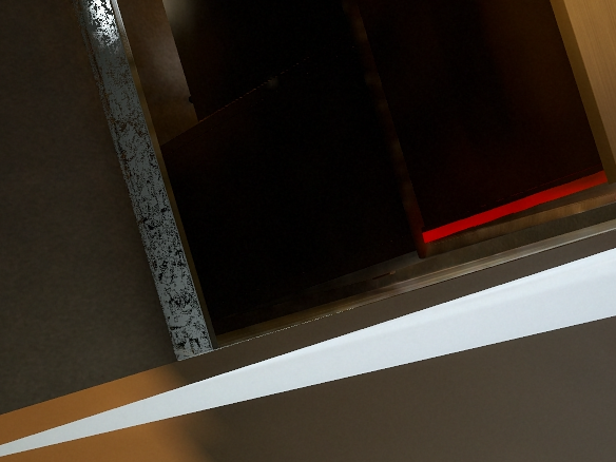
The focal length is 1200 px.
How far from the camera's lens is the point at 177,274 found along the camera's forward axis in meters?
2.359

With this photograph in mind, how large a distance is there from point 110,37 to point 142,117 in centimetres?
17.0

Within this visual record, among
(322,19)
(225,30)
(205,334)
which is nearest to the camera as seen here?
(322,19)

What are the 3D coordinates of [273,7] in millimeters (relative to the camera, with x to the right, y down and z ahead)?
(-59, -387, 2092)

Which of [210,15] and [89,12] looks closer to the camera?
[210,15]

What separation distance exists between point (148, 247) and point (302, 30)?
618mm

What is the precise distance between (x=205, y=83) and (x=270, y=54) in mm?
216

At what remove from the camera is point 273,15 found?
2095mm

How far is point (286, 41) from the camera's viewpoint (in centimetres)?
208.2

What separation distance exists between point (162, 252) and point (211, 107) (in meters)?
0.311

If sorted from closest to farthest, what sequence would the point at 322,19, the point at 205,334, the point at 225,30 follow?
1. the point at 322,19
2. the point at 225,30
3. the point at 205,334

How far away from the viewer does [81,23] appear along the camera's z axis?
8.075 feet

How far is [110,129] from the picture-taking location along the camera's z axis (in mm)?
2453

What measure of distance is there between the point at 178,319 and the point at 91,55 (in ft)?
1.849

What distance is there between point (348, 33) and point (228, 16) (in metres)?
0.328

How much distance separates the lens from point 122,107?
7.872 feet

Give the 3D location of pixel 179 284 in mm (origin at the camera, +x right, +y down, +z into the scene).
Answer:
(-250, 104, 2360)

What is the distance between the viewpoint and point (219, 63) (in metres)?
2.244

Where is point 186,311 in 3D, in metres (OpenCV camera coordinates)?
(-0.241, 0.160, 2.391)

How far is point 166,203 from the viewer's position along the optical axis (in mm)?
2343

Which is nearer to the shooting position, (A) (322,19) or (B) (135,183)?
(A) (322,19)

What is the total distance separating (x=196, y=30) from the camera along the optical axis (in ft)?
7.484

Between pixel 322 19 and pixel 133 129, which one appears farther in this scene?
pixel 133 129
